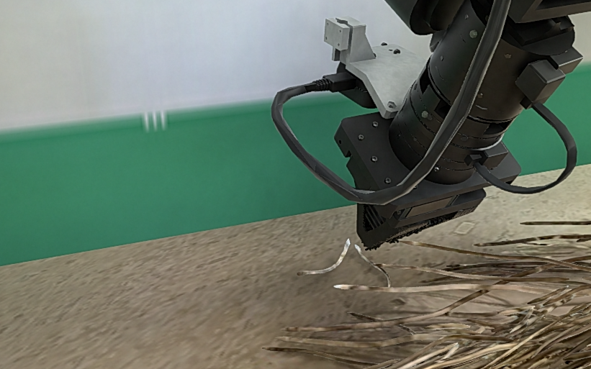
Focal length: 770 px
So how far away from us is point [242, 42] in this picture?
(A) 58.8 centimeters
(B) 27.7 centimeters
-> (A)
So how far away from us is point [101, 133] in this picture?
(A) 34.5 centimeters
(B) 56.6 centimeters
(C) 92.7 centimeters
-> (B)
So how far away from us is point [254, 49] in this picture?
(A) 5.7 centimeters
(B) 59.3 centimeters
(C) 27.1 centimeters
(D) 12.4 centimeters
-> (B)
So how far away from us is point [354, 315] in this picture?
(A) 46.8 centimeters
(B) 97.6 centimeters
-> (A)
